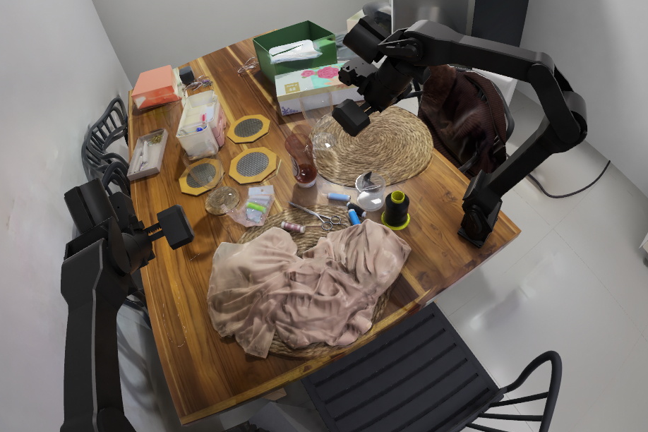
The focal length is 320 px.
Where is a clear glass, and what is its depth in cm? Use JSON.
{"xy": [317, 101], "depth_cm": 85.0}
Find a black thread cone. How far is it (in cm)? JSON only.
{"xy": [397, 199], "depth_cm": 69.3}
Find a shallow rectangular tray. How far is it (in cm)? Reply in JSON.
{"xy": [159, 150], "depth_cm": 99.9}
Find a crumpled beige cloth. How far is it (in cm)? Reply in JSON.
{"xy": [279, 284], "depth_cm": 60.3}
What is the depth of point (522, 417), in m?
0.460
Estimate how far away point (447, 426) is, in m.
0.652
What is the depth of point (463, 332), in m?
1.212
